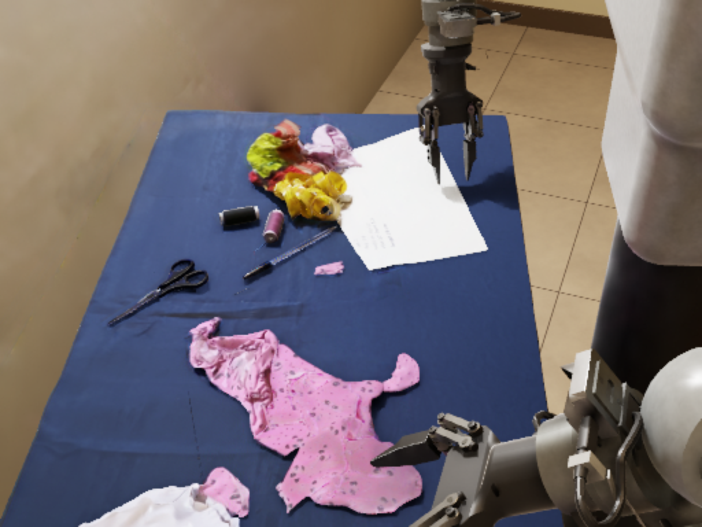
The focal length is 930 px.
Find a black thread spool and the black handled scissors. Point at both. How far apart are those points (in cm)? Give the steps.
Black thread spool: at (232, 216), depth ~ 130.5 cm
Black handled scissors: at (183, 273), depth ~ 122.8 cm
Offset across the image ~ 9.8 cm
Depth offset = 130.5 - 122.8 = 7.7 cm
Straight-line distance = sqrt(offset across the image**2 + depth offset**2) = sqrt(9.8**2 + 7.7**2) = 12.5 cm
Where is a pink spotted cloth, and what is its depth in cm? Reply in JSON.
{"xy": [331, 428], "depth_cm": 102.0}
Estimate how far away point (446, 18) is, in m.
1.222
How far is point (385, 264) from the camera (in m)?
1.244
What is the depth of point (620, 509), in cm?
50.9
